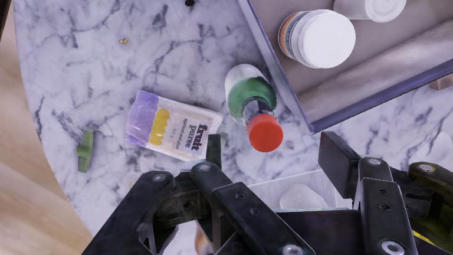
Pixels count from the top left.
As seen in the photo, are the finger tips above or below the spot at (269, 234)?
Above.
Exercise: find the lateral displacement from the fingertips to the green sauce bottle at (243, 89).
0.6 cm left.
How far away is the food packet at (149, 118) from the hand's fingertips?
20.9 cm.
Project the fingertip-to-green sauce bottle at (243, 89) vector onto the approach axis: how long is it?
9.5 cm.
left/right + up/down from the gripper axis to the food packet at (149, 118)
11.0 cm left, 4.2 cm down.
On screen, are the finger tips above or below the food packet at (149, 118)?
Below.
